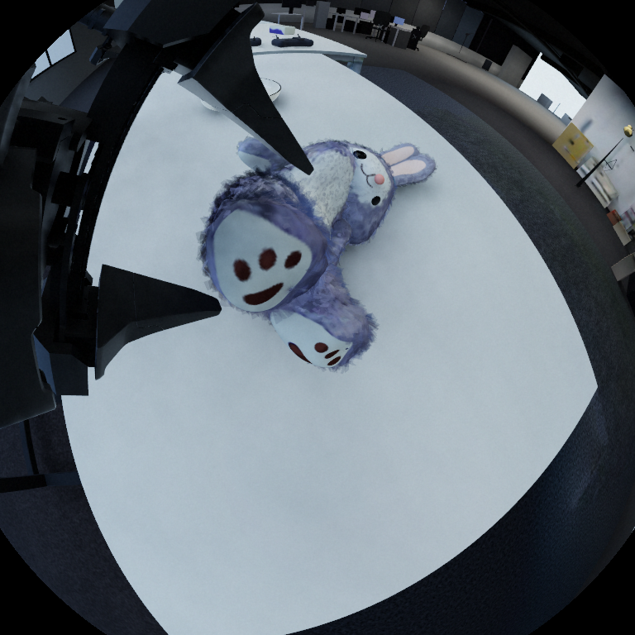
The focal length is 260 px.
Along the camera's viewing axis, the purple rabbit doll located at (279, 252) is 9.5 cm out.
From where the picture was taken, the spot at (186, 575) is about 14.6 cm away.
Weighing the spot at (193, 129) against the spot at (365, 400) for camera distance, the nearer is the spot at (365, 400).
Measured from the camera, the farther of the spot at (140, 546) and the spot at (412, 599) is the spot at (412, 599).
The estimated distance from the spot at (140, 546) to the purple rabbit doll located at (279, 252) is 31.0 cm.
